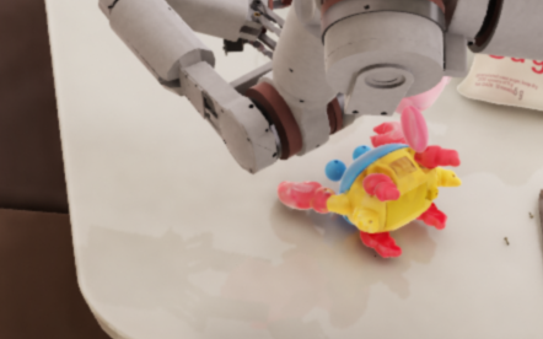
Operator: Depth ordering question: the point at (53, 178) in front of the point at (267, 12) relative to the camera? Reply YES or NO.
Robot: NO
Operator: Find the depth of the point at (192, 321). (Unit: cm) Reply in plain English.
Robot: 234 centimetres.
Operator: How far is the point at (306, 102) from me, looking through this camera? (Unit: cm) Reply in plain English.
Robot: Estimated at 211 centimetres.
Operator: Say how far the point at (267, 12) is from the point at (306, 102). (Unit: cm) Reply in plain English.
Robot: Close to 31 centimetres.
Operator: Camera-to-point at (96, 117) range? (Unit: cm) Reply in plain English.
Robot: 253 centimetres from the camera.
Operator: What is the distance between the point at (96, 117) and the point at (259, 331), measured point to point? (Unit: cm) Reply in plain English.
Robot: I'd say 32 centimetres.
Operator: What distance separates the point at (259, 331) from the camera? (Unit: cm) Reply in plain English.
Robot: Around 235 centimetres.
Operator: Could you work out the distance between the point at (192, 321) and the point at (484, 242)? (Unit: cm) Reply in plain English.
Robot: Approximately 36 centimetres.
